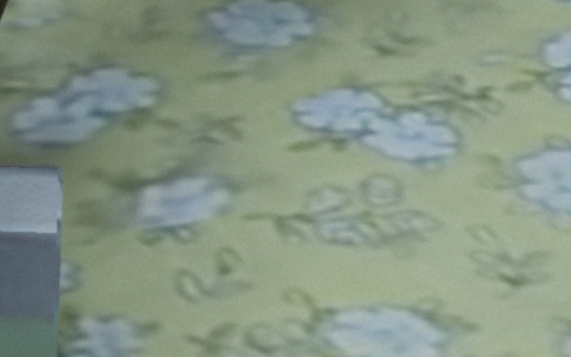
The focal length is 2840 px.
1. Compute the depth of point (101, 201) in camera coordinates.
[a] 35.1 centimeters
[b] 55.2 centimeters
b
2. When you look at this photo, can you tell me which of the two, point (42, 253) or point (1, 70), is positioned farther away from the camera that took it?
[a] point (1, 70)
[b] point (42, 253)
a
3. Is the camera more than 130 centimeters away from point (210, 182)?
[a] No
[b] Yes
a
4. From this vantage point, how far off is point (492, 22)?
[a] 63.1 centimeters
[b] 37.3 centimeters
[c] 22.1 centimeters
a
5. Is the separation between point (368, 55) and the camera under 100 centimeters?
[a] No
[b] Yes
b
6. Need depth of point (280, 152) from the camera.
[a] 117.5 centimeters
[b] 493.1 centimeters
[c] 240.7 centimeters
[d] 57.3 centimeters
d
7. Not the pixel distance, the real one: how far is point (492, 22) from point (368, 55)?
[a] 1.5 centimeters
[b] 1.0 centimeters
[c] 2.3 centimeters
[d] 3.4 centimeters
d
